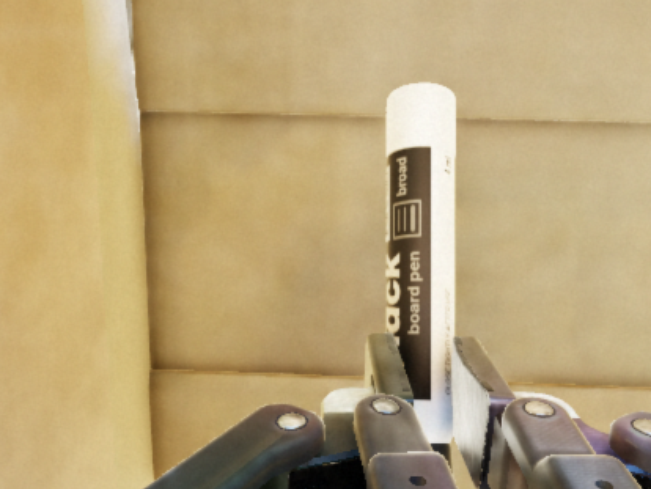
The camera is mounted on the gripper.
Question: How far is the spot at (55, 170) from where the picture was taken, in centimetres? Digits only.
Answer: 15.1

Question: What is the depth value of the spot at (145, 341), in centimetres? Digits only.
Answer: 26.9

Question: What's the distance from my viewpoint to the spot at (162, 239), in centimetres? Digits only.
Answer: 26.3

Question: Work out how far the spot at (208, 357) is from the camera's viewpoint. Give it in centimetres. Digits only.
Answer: 27.5

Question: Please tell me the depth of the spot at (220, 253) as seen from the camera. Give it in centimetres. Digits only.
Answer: 26.4

